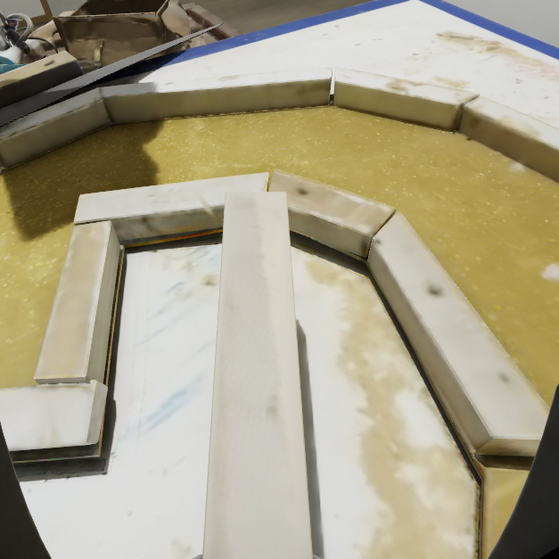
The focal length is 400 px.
Is the light wooden block seen at x=248, y=461 farther from the camera than pixel x=515, y=21, or is it the other way around? pixel x=515, y=21
Which one's nearer, pixel x=254, y=196 or pixel x=69, y=141? pixel x=254, y=196
Compare the depth of pixel x=372, y=69 and pixel x=374, y=441. Which is farther? pixel x=372, y=69
How far into the scene is pixel x=480, y=346, counting from the camera (centimetres)? Round it. ~20cm
